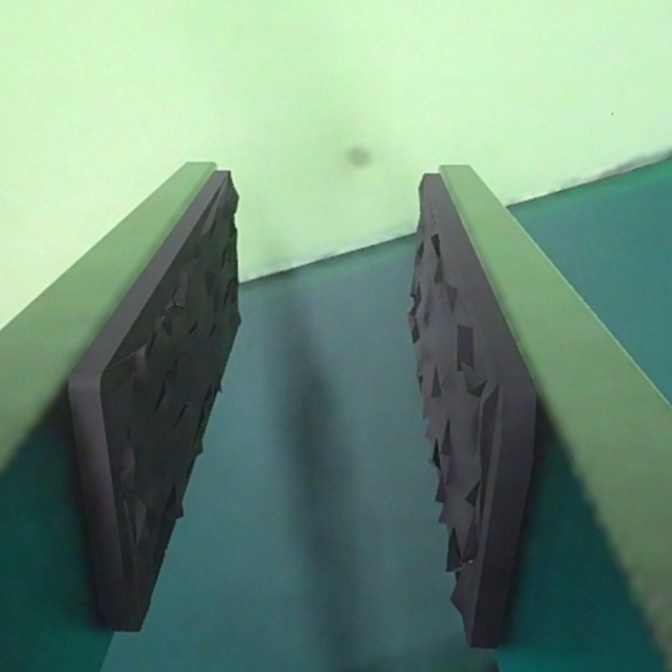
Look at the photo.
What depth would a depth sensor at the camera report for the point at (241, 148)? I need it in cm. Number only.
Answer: 14.3
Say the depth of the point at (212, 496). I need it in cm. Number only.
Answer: 14.8
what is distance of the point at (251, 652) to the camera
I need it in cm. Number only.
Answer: 14.8
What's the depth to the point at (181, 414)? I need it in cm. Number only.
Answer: 6.2
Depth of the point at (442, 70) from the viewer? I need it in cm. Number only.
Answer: 14.1
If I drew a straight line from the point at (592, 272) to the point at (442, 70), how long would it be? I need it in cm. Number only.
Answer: 5.1
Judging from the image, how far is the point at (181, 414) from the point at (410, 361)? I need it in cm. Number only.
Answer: 8.9
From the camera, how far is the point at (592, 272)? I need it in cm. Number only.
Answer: 14.4
